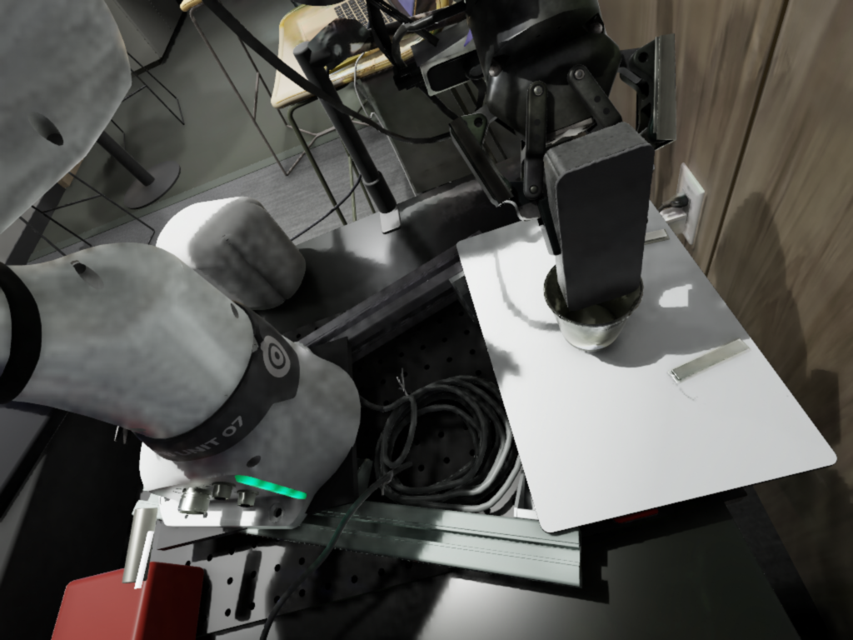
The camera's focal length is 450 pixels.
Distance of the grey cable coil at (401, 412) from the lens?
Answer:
Its depth is about 43.4 cm.
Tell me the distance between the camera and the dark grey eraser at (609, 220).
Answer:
Estimated at 27.2 cm.
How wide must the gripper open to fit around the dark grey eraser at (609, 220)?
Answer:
Close to 5.6 cm.
